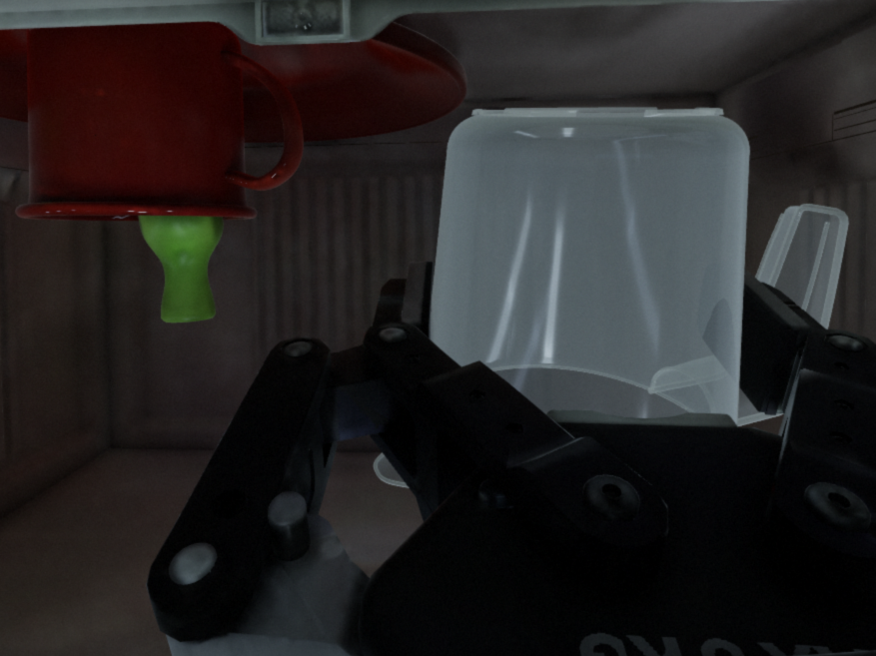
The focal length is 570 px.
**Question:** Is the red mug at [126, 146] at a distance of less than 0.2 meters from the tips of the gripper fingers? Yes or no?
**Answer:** yes

